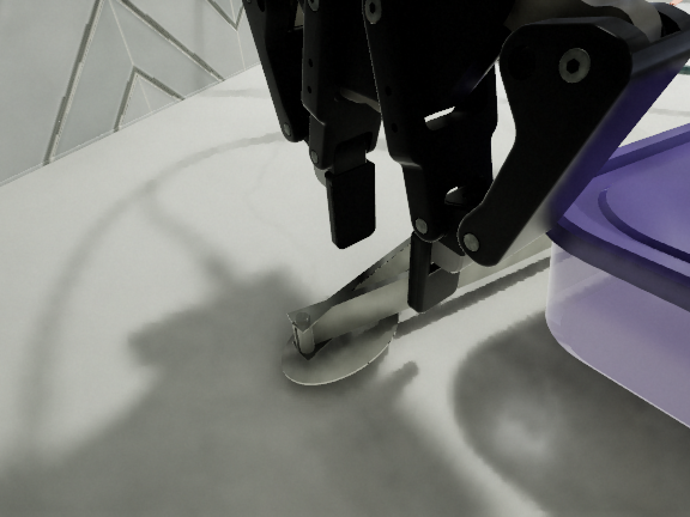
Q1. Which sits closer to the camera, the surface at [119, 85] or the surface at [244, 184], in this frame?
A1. the surface at [244, 184]

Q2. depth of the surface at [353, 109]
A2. about 141 millimetres

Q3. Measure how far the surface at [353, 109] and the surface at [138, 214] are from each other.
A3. about 187 millimetres

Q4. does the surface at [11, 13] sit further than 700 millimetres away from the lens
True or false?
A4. false

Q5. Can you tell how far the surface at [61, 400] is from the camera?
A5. about 166 millimetres

